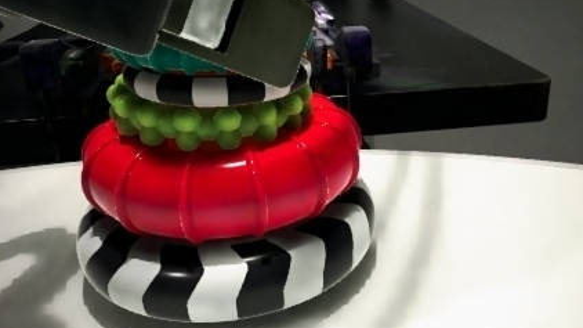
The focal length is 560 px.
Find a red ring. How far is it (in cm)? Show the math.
Pixel: (115, 165)
Endpoints: (83, 191), (359, 155)
Size in pixels = √((359 − 83)² + (191 − 155)²) = 278 px
Physical size ≈ 8.7 cm
Distance = focal length × physical size / size in pixels = 560 × 8.7 / 278 = 17.5 cm
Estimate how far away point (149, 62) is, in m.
0.155
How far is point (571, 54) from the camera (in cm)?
141.1
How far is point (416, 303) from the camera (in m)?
0.179
